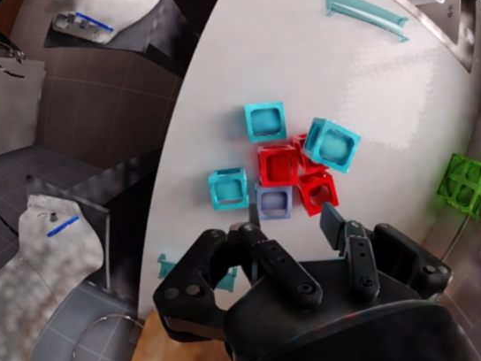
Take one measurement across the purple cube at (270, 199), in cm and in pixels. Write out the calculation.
Physical size: about 4.6 cm
Edges: (255, 199), (291, 199)
Size in the image = 291 - 255 = 36 px
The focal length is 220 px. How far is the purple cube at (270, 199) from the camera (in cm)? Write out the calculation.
Depth = focal length * physical size / size in the image = 220 * 4.6 / 36 = 28.1 cm
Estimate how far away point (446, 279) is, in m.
0.067
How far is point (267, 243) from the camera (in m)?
0.099
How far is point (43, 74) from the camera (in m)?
0.838
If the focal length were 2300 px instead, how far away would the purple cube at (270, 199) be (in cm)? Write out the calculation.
Depth = focal length * physical size / size in the image = 2300 * 4.6 / 36 = 293.9 cm
